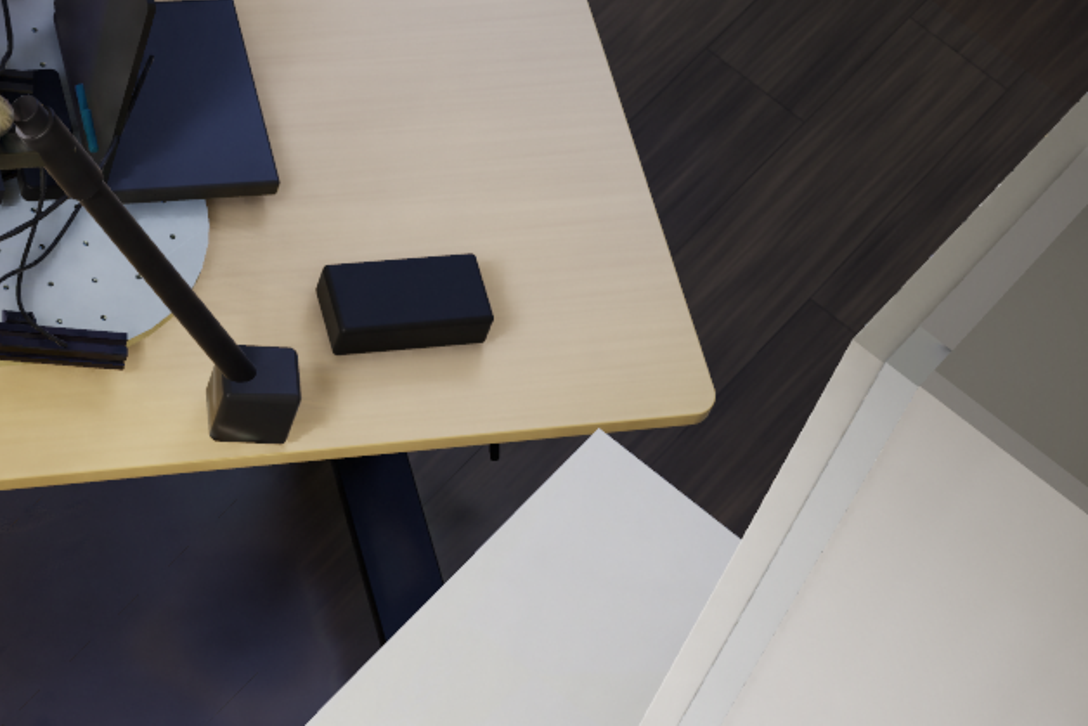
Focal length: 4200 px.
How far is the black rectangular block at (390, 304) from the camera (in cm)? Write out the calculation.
Actual span ≈ 15.1 cm
Endpoints: (320, 311), (488, 296)
Span in pixels = √((488 − 320)² + (311 − 296)²) = 169 px
Depth = focal length × actual span ÷ span in pixels = 4200 × 15.1 ÷ 169 = 375.3 cm
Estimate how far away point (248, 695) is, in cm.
448.1
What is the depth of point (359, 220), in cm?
383.1
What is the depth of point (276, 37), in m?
3.930
